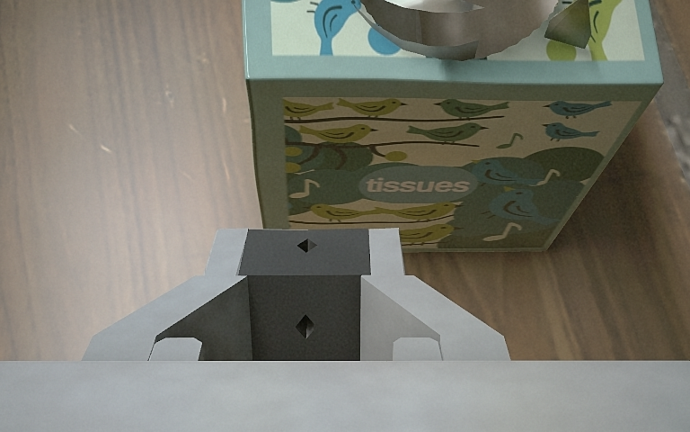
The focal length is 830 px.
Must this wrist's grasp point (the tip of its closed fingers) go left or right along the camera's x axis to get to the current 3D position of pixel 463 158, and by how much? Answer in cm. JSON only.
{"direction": "right", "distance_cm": 4.2}

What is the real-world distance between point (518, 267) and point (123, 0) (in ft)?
0.700

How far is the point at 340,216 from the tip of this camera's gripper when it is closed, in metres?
0.158

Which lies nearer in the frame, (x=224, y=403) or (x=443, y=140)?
(x=224, y=403)

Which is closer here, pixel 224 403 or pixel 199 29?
pixel 224 403

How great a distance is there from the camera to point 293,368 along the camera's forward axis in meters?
0.085

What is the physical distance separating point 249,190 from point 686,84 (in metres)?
0.195

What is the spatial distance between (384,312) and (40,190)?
0.266 meters

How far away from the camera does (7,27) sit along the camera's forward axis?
374mm

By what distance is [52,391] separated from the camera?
80 mm

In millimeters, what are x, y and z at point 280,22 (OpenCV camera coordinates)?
(-17, -51, 220)

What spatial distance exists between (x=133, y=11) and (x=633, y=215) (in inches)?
9.30

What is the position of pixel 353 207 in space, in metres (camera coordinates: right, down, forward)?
(0.003, -0.003, 0.289)

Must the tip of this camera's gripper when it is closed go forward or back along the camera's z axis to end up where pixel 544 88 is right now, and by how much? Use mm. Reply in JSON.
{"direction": "forward", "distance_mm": 78}

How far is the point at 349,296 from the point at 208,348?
0.021 meters

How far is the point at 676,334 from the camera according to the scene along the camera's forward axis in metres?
0.320

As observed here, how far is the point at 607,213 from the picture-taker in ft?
1.111

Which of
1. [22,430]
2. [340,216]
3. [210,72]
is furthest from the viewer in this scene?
[210,72]

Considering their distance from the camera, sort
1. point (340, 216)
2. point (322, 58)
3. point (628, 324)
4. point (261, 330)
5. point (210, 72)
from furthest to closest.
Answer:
point (210, 72) > point (628, 324) > point (340, 216) > point (322, 58) > point (261, 330)

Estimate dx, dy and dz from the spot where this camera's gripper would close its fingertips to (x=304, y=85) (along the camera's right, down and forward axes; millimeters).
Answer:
(-5, -42, 77)

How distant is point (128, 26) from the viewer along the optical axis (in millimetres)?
374

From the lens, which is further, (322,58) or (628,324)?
(628,324)

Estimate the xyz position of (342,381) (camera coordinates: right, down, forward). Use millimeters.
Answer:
(0, 16, 82)

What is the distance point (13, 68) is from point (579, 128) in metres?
0.252

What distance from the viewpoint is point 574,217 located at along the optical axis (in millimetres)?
338

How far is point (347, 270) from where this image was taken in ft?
0.391

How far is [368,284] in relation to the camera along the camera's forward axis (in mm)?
116
